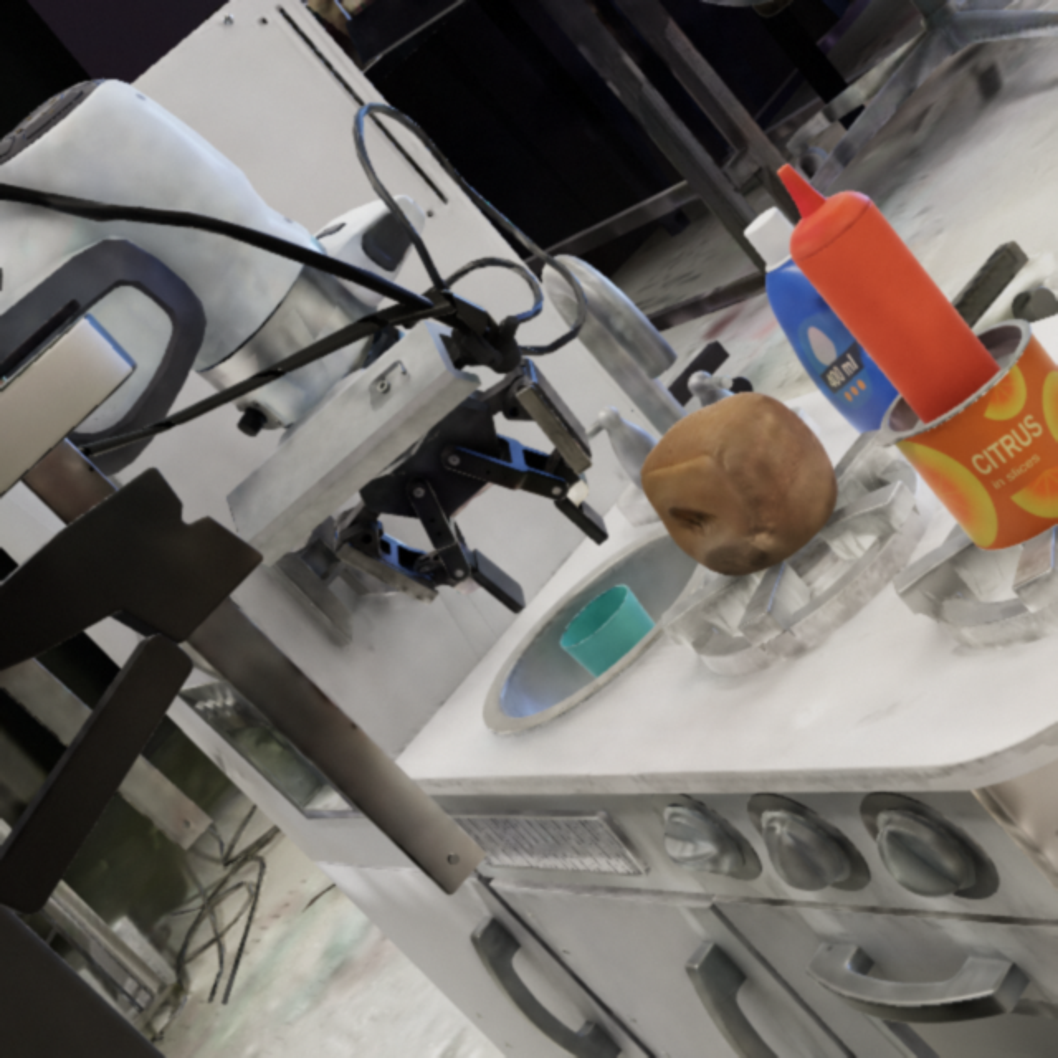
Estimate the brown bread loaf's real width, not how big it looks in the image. Looks like 8.0 cm.
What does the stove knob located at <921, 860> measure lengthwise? That's around 4.0 cm.
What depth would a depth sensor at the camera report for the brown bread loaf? 81.2 cm.
